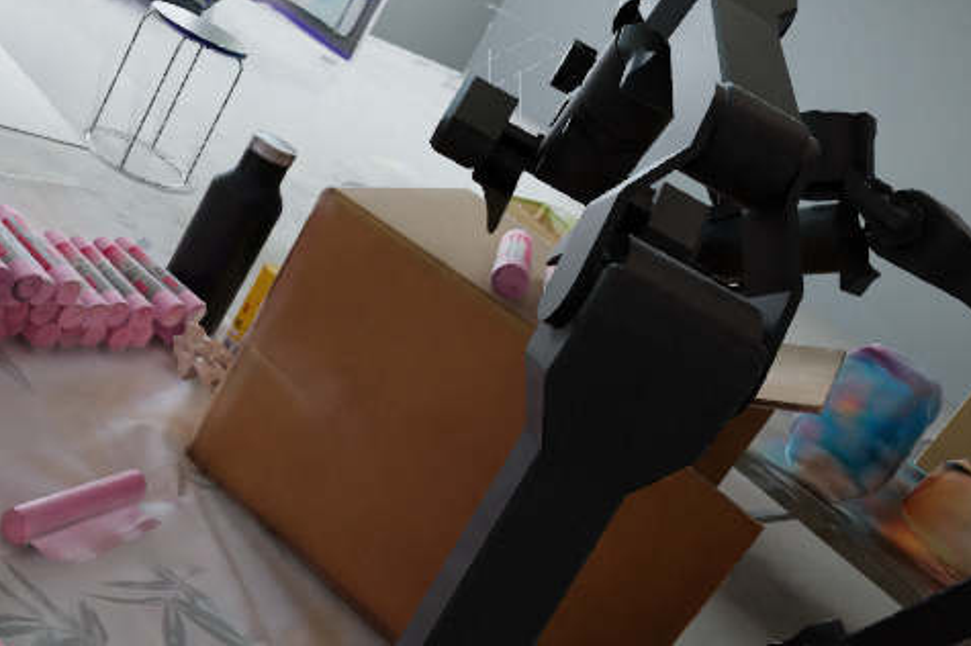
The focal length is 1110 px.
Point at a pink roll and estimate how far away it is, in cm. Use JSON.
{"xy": [95, 508], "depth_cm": 76.0}
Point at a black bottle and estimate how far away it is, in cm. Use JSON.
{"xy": [225, 260], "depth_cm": 109.4}
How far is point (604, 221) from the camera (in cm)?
41.9
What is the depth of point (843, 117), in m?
0.895
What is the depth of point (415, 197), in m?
0.929
